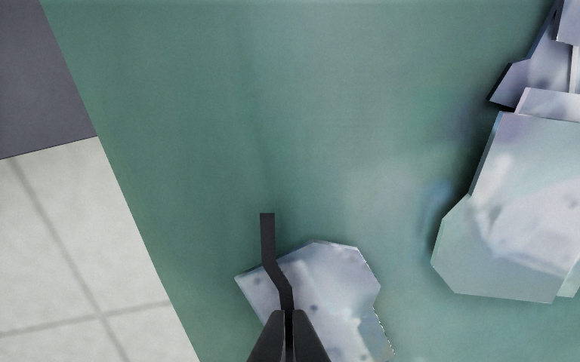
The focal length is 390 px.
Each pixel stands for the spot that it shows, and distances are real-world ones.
1. Distance from pixel <150, 45> to pixel <360, 296>? Roughly is fine.
Approx. 3in
2. Give the depth of pixel <360, 296> relative to the camera. Roughly is fine.
Approx. 4in
3. How far apart are pixel <361, 109> and the grey plate at pixel <520, 247> in real space, point to point? Roughly is fine.
Approx. 2in
4. How far are pixel <168, 314> and pixel <80, 25> from each other? Roughly is fine.
Approx. 44in
5. Can you tell how far the grey plate at pixel <520, 247> is from the camera? Roughly is fine.
Approx. 4in
6. Could you figure out which of pixel <313, 200> and pixel <168, 314> is farther away?
Pixel <168, 314>
7. Depth of pixel <80, 25> from the viewer? Roughly is fine.
Approx. 3in
